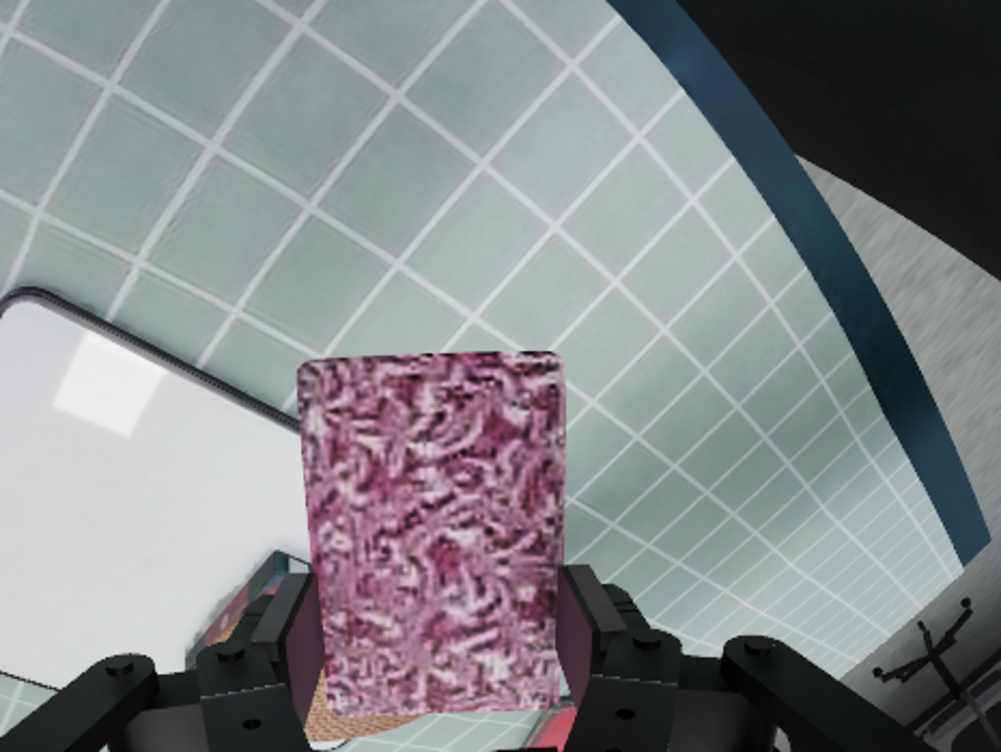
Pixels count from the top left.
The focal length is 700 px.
[request] What's the minimum gripper opening that fits around the playing card at column 457, row 619 in cm? Leave out the unit.
[reply] 5.6
